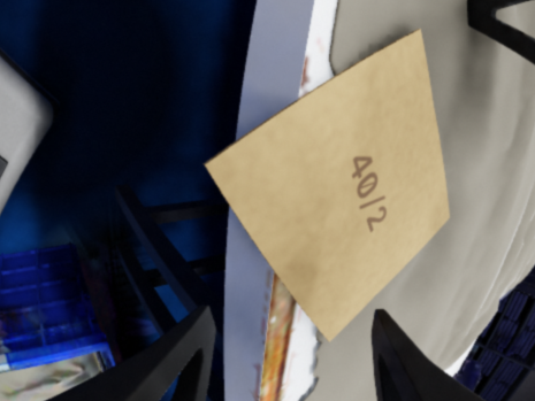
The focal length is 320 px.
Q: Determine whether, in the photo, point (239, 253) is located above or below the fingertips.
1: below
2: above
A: 2
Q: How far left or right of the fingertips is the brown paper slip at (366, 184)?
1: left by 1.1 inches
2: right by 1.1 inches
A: 2
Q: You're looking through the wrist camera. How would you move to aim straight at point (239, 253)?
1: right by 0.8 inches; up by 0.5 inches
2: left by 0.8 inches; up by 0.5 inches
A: 2
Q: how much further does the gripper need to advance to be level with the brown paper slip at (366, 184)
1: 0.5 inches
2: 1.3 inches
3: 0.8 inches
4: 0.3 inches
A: 2
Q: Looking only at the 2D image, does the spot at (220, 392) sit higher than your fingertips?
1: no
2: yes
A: 1
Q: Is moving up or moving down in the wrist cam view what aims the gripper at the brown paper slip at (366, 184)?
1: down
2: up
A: 2
